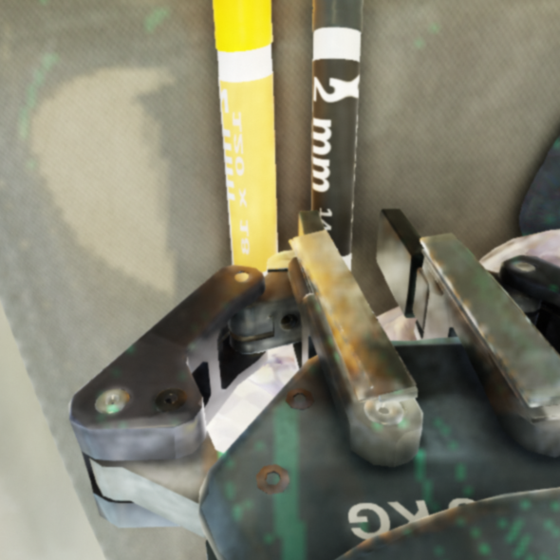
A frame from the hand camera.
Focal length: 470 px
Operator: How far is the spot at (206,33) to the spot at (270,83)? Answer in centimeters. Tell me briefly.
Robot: I get 2.7 cm.
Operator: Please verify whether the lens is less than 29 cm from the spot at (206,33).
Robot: Yes
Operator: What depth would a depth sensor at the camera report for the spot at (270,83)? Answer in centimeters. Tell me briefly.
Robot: Approximately 14.9 cm.
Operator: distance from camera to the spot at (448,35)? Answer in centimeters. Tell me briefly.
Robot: Its depth is about 15.3 cm.
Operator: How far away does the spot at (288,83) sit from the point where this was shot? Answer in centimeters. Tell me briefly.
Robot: I'd estimate 15.8 cm.
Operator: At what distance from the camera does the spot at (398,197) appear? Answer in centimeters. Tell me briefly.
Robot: I'd say 18.1 cm.
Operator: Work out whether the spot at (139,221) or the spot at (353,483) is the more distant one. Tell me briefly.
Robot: The spot at (139,221) is further.
